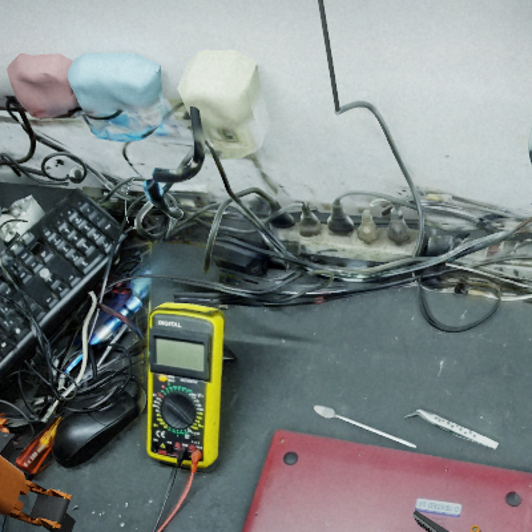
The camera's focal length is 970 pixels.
The yellow multimeter at (194, 440) width, in centimeters? Roughly is fine. Don't use digits.
Answer:
Nine centimetres
How far off is the yellow multimeter at (194, 440) from whoever took this picture, in centimeters? Roughly is fine. Don't use digits.
Answer:
One hundred twenty centimetres
How far does the yellow multimeter at (194, 440) extend at its longest, in centimeters? Roughly is fine. Don't use digits.
Answer:
Twenty centimetres
